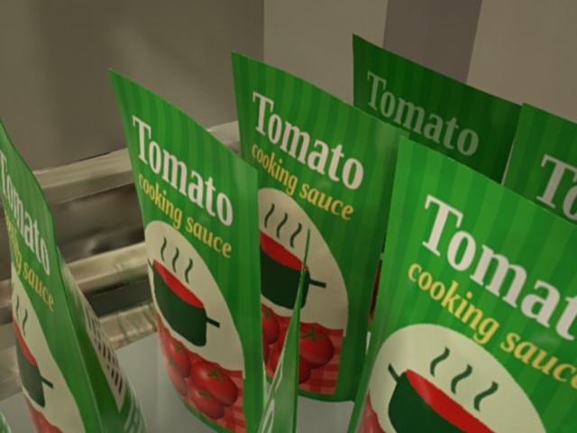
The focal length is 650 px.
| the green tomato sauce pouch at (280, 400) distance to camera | 13 centimeters |
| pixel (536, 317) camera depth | 20 centimeters |
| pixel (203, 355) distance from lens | 29 centimeters |
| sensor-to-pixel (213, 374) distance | 29 centimeters |
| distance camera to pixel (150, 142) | 26 centimeters |
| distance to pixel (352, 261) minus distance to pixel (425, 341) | 5 centimeters |
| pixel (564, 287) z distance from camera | 19 centimeters |
